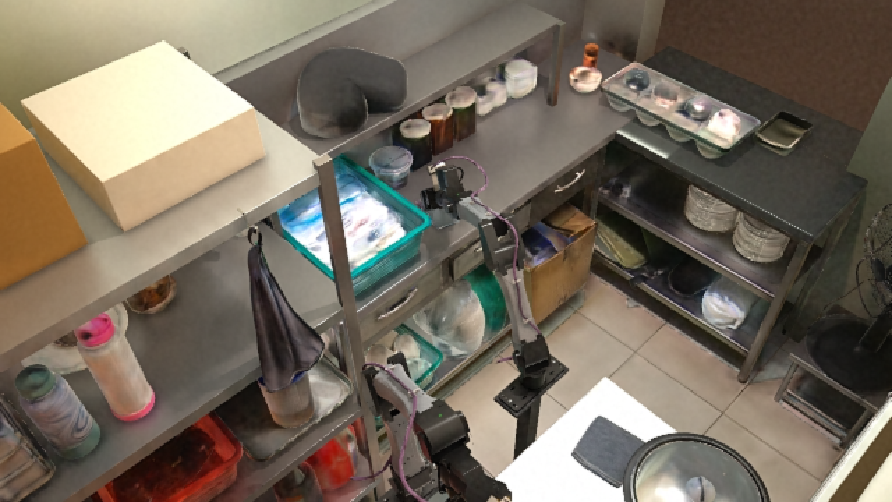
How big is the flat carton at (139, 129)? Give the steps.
Actual span ≈ 34.8 cm
Opposite edges: (65, 170), (223, 85)
Apparent span = √((223 − 65)² + (170 − 85)²) = 179 px
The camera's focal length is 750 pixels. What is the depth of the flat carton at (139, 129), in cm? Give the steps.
Depth = focal length × actual span ÷ apparent span = 750 × 34.8 ÷ 179 = 145.8 cm
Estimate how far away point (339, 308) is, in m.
1.836
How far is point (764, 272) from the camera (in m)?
2.655
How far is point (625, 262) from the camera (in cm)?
305.7
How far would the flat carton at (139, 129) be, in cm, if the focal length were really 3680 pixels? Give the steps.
Depth = focal length × actual span ÷ apparent span = 3680 × 34.8 ÷ 179 = 715.4 cm
